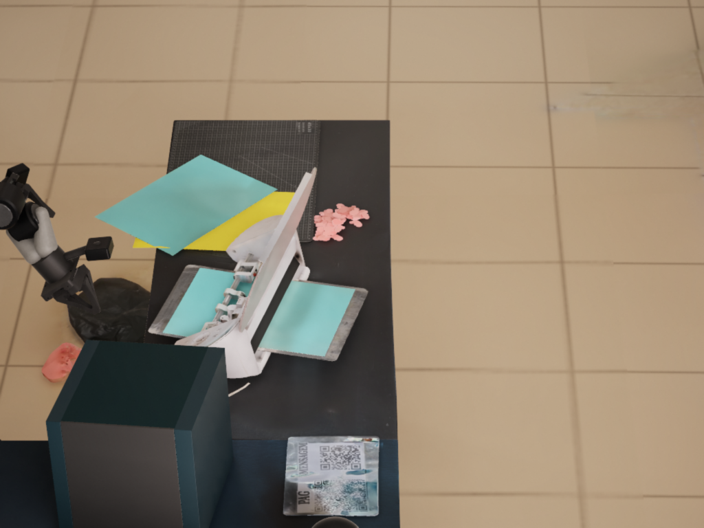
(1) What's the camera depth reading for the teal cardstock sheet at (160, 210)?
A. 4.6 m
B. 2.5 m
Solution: A.
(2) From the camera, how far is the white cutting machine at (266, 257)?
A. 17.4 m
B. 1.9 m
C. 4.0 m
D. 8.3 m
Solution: C.
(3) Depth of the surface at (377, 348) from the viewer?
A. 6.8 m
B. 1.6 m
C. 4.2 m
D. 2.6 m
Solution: C.
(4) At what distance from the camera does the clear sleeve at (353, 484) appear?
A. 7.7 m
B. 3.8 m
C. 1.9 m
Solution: B.
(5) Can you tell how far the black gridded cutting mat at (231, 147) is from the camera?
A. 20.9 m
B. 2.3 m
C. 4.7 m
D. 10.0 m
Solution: C.
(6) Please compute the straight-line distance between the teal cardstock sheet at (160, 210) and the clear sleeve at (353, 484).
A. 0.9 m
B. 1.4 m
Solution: A.
